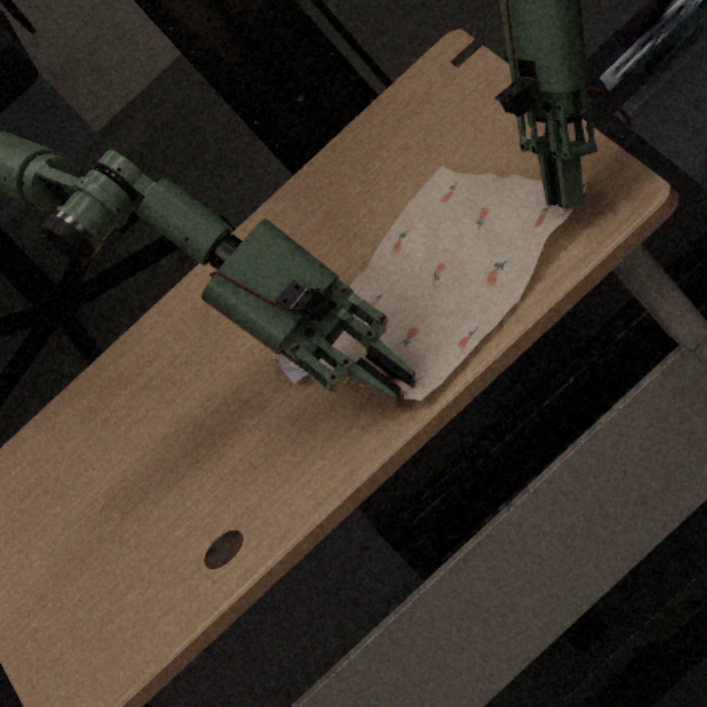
- As seen in the photo, which lies farther from the camera: the spot at x=26, y=621 or the spot at x=303, y=82? Reply in plain English.
- I think the spot at x=303, y=82.
- Using depth, how far is the spot at x=509, y=486 from the spot at x=178, y=592? Reply in plain English.
- They're about 0.69 metres apart.
- How far is the spot at x=178, y=592 from where the picture was taken? Reply in plain English.
- The depth is 3.16 metres.
- The spot at x=63, y=512 — depth? Reply in plain English.
- Estimated at 3.42 metres.
